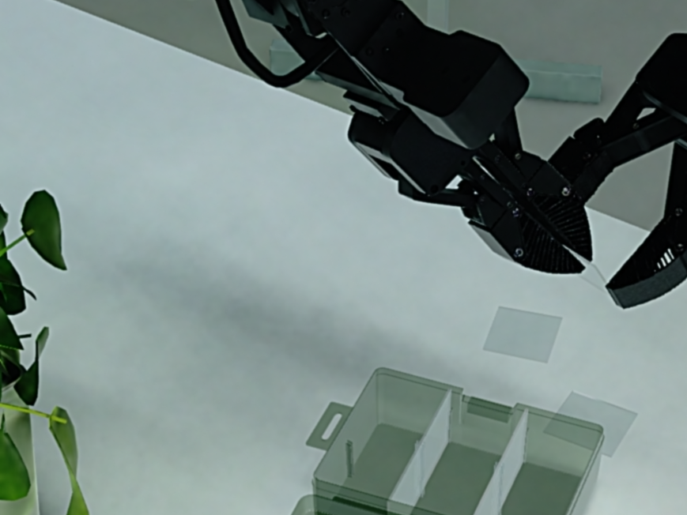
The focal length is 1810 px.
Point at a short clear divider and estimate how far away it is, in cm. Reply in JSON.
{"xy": [503, 336], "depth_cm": 129.0}
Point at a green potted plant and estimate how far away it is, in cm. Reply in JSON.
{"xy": [23, 514], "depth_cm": 111.9}
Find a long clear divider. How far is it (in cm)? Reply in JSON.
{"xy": [418, 470], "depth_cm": 115.0}
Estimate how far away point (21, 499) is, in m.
1.109
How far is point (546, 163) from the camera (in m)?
1.064
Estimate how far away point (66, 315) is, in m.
1.285
